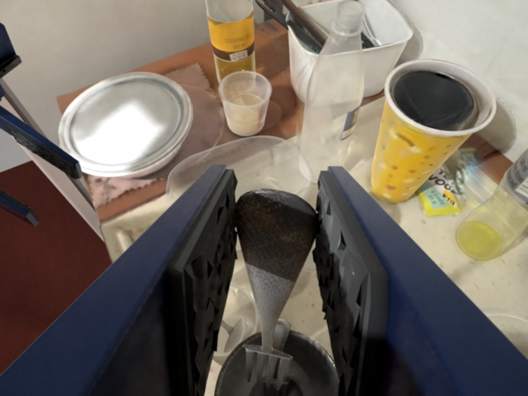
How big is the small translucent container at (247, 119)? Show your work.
Physical size ≈ 9.8 cm
Opposite edges: (239, 71), (257, 132)
Apparent size = √((257 - 239)² + (132 - 71)²) = 64 px
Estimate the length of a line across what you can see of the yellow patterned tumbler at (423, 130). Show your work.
Physical size ≈ 11.0 cm
Opposite edges: (384, 88), (448, 157)
Apparent size = √((448 - 384)² + (157 - 88)²) = 94 px
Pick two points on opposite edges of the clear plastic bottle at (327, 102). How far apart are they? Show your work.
Physical size ≈ 6.7 cm
Opposite edges: (305, 99), (360, 107)
Apparent size = √((360 - 305)² + (107 - 99)²) = 56 px
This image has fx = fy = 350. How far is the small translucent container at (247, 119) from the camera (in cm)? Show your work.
Distance from the camera = focal length × physical size / apparent size = 350 × 9.8 / 64 = 53.6 cm
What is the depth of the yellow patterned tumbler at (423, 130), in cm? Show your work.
Distance from the camera = focal length × physical size / apparent size = 350 × 11.0 / 94 = 41.0 cm
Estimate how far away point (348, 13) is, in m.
0.341
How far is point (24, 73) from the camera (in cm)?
68.4
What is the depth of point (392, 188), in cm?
48.7
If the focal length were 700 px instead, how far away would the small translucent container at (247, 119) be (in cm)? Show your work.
Distance from the camera = focal length × physical size / apparent size = 700 × 9.8 / 64 = 107.2 cm
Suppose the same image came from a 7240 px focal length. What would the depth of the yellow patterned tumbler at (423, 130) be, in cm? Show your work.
Distance from the camera = focal length × physical size / apparent size = 7240 × 11.0 / 94 = 847.2 cm
